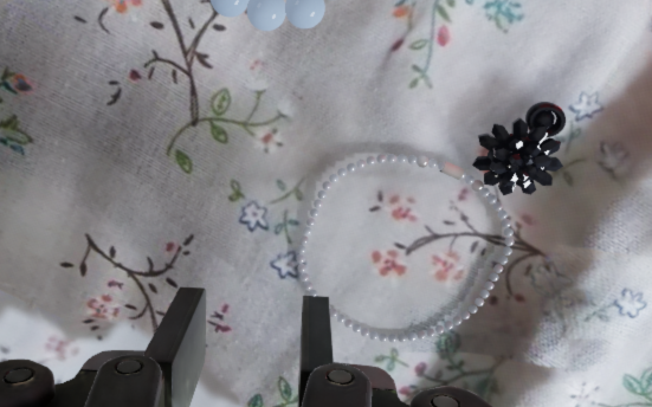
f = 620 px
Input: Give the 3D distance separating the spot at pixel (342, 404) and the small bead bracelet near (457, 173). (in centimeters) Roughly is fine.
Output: 10
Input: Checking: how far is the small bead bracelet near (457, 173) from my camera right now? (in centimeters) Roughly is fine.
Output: 19
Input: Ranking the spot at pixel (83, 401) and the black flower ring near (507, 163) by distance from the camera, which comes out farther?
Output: black flower ring near (507, 163)
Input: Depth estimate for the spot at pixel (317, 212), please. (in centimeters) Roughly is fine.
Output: 19
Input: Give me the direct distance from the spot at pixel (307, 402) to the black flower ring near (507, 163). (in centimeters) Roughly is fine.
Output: 10
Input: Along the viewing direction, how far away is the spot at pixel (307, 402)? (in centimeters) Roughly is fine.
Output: 11
